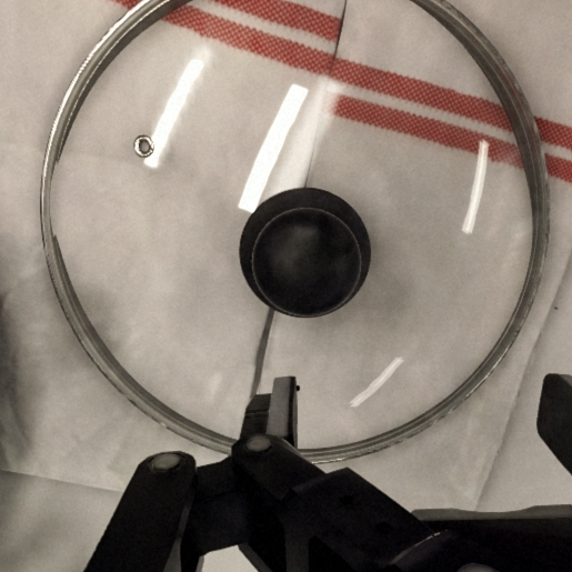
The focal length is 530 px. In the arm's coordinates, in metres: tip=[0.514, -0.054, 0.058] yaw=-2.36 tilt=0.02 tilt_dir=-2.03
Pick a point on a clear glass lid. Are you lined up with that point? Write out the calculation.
Clear glass lid: pixel (399, 182)
Spot straight below the gripper: (374, 311)
Gap right in the image ≈ 0.008 m
Gap up in the image ≈ 0.059 m
Image right, in the arm's axes = (cos(yaw), sin(yaw)) = (cos(-2.36), sin(-2.36)) = (-0.710, -0.704)
Image up, in the arm's axes = (-sin(yaw), cos(yaw)) = (0.704, -0.710)
Move = gap right × image right + gap up × image up = 0.008 × (-0.710, -0.704) + 0.059 × (0.704, -0.710) = (0.036, -0.048) m
Goal = tip + move = (0.514, -0.054) + (0.036, -0.048) = (0.550, -0.102) m
Distance to move = √(0.036² + (-0.048)²) = 0.060 m
Lined up (within 0.02 m)? 0.060 ≥ 0.02, so no
